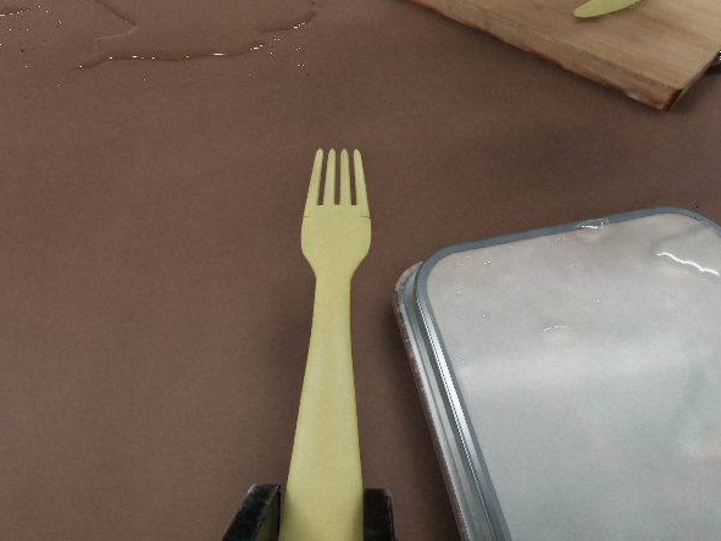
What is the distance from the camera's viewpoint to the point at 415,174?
262 millimetres

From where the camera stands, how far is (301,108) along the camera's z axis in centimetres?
29.8

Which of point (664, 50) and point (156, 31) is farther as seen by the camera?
point (156, 31)

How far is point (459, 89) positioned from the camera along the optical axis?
0.307 meters

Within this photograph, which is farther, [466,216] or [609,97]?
[609,97]

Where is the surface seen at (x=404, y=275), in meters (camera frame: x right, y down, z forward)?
(0.020, 0.002, 0.198)

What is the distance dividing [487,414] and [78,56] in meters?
0.391

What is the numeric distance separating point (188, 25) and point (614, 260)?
14.25 inches

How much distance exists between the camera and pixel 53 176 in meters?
0.265

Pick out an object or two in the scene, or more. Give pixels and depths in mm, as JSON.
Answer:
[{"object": "yellow knife", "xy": [593, 7], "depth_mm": 324}, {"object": "yellow fork", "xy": [305, 530], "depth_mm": 105}]

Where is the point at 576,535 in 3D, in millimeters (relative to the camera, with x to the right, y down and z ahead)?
(64, 78, 127)

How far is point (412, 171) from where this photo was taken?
26.3 centimetres

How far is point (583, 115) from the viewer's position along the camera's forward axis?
0.948ft

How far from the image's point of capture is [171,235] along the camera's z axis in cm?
23.9

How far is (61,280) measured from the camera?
0.732 feet

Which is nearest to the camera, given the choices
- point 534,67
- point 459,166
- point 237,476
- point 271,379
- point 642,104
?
point 237,476

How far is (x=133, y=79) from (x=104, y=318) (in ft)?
0.661

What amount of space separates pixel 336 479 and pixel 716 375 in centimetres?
13.9
